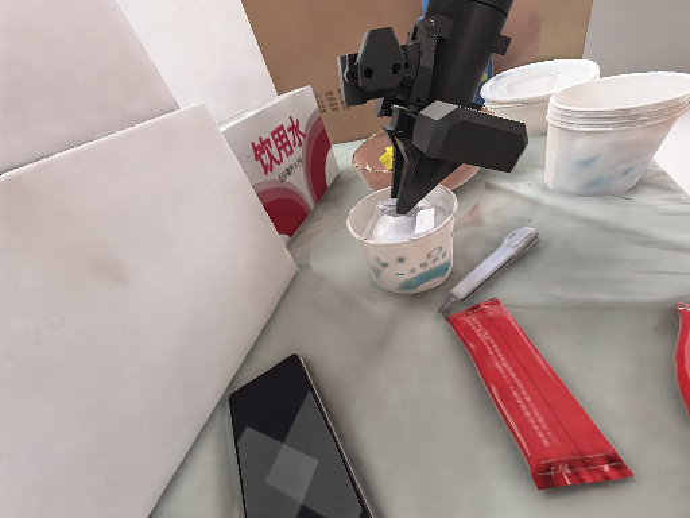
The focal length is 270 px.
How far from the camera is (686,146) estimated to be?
3.750 feet

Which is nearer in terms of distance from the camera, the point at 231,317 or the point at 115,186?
the point at 115,186

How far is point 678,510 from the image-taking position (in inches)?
5.20

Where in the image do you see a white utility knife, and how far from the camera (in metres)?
(520, 235), 0.288 metres

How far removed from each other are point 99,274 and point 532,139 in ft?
2.054

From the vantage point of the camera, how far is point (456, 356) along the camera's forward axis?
223 millimetres

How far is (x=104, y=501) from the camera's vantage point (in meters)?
0.175

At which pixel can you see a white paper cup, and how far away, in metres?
(411,258), 0.253 metres

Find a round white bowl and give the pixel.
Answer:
[570,72]

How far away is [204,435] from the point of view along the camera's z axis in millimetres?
236

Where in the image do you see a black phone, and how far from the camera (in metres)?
(297, 462), 0.188 metres

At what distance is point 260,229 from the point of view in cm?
32.2

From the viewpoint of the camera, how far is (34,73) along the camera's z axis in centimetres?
16.5

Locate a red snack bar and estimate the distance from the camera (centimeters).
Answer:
(572, 435), 15.5 centimeters

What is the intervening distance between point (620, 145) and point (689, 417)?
0.840ft

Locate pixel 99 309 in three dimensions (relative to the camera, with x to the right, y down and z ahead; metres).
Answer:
(-0.163, 0.034, 0.179)

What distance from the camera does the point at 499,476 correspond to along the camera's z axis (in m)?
0.160

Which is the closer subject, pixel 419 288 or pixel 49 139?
pixel 49 139

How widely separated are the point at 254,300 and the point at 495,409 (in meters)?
0.244

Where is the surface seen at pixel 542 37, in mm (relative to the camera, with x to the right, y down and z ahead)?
(396, -445, 541)

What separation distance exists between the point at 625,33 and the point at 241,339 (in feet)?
6.956

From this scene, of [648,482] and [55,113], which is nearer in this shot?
[648,482]
